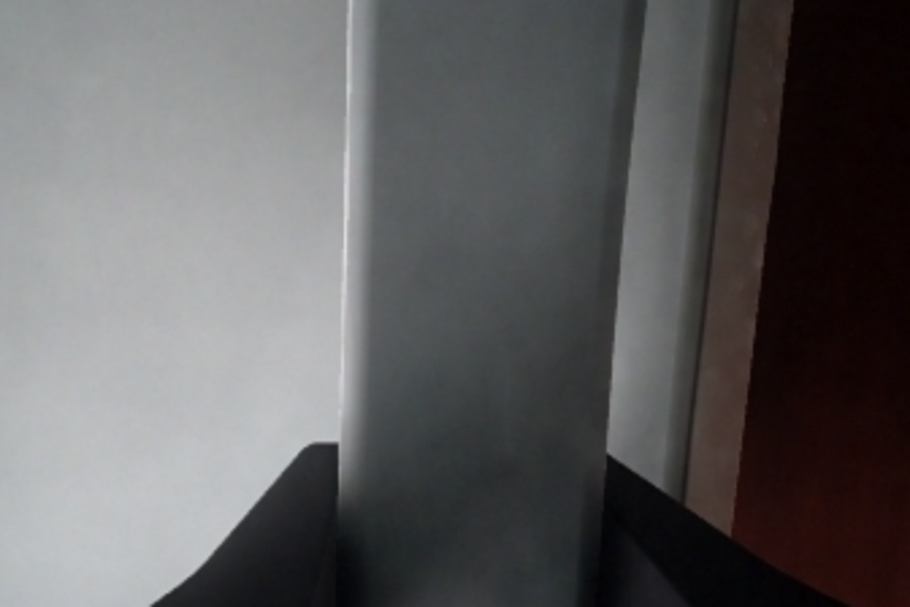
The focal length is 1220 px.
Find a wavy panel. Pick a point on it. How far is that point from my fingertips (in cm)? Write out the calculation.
Where the fingertips would meet: pixel (447, 503), depth ≈ 10.9 cm
Wavy panel: pixel (456, 210), depth ≈ 7.7 cm
Forward = object depth − fingertip depth = 7.7 − 10.9 = -3.2 cm
Right of the fingertips ≈ -0.2 cm
Down from the fingertips ≈ -2.0 cm
Distance = √(forward² + right² + down²) = √((-3.2)² + (-0.2)² + (-2.0)²) = 3.8 cm
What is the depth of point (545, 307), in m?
0.08
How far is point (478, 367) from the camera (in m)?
0.08
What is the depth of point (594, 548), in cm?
8.3
